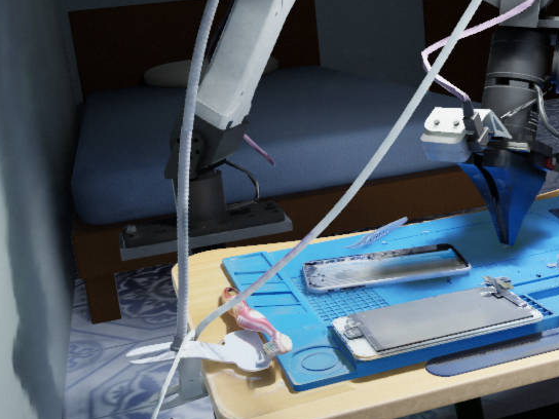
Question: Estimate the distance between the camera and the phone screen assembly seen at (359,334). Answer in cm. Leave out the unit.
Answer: 57

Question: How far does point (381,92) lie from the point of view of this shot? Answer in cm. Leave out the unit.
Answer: 250

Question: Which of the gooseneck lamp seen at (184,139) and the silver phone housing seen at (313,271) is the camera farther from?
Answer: silver phone housing

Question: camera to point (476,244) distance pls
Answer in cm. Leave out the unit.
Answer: 77

